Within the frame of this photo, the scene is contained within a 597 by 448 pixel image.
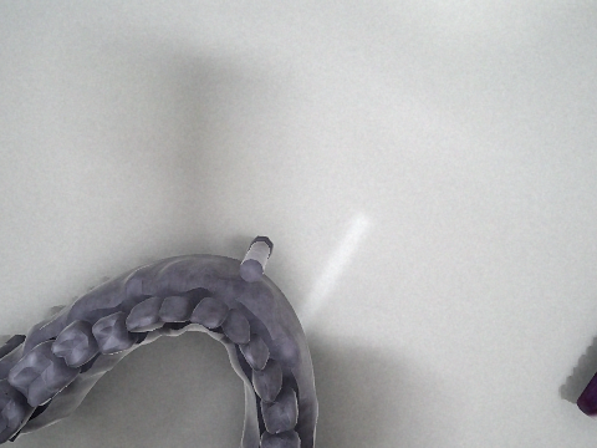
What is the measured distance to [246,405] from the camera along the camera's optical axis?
0.119m

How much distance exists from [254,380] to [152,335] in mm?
24

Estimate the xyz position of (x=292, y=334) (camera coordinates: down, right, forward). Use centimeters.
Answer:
(2.4, -0.1, 11.2)

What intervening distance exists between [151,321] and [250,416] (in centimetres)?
3.5

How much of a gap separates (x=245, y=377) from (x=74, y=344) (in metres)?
0.035

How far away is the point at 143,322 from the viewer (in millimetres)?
98

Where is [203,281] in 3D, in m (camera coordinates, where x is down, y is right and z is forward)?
(0.012, -0.020, 0.105)

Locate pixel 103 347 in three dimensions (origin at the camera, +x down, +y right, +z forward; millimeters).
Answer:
(24, -38, 100)

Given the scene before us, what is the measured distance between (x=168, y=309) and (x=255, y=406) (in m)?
0.029

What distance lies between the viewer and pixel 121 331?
0.102 meters

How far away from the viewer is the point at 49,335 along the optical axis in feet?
0.348

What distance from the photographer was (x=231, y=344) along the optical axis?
0.106 metres

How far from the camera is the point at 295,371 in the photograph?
0.107 m

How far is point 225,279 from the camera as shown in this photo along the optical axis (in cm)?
10.7

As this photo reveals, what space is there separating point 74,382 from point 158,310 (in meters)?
0.028

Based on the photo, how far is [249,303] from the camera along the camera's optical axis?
0.105 metres

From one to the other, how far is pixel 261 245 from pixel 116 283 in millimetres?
33

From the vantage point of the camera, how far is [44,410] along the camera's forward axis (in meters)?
0.107
